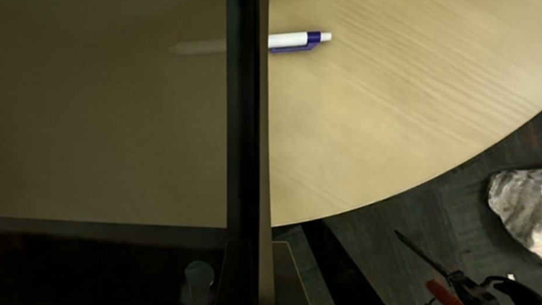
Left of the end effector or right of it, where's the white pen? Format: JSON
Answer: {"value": "right"}
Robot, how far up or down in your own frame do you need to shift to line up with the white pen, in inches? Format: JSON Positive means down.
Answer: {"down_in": -4.7}
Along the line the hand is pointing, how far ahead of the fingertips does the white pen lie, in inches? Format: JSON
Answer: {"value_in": 4.7}
